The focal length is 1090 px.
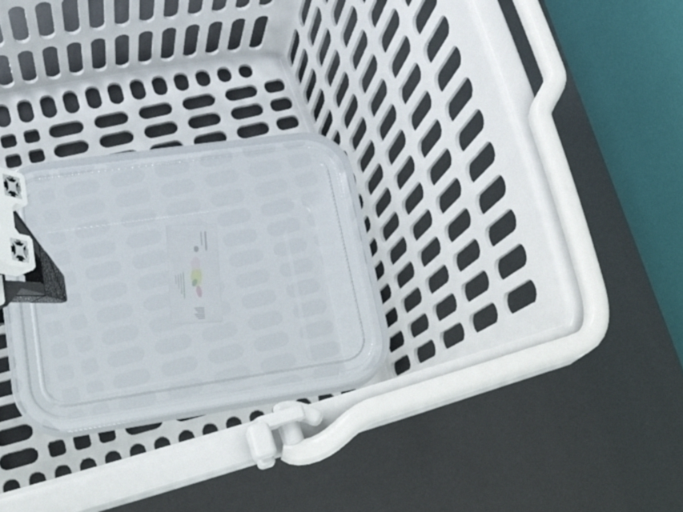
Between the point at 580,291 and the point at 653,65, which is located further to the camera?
the point at 653,65

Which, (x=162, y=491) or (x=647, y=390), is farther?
(x=647, y=390)

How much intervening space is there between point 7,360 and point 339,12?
321mm

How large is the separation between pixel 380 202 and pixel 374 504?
193 millimetres

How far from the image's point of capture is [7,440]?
2.032 feet

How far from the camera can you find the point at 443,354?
0.58m

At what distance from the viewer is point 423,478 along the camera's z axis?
2.131 feet

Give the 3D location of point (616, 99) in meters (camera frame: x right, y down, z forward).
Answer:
(0.240, -0.137, 0.953)

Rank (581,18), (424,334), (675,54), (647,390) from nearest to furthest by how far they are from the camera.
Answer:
(424,334), (647,390), (675,54), (581,18)

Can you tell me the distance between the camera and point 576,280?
449 millimetres

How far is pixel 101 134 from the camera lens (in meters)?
0.69

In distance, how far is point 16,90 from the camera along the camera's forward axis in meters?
0.69

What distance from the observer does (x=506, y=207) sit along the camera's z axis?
0.49m

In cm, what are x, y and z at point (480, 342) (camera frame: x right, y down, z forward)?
(6.8, 4.2, 53.1)

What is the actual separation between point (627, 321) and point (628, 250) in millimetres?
50

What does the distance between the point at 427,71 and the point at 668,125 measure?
407 mm

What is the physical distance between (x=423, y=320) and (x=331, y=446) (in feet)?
0.94

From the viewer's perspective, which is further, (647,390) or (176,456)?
(647,390)

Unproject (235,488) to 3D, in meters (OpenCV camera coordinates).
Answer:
(-0.061, 0.135, 0.630)

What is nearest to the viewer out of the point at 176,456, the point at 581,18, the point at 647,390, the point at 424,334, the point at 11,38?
the point at 176,456

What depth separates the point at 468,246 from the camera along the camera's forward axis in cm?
70.5

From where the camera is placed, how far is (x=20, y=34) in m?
0.71

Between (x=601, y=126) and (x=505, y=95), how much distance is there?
21.25 inches
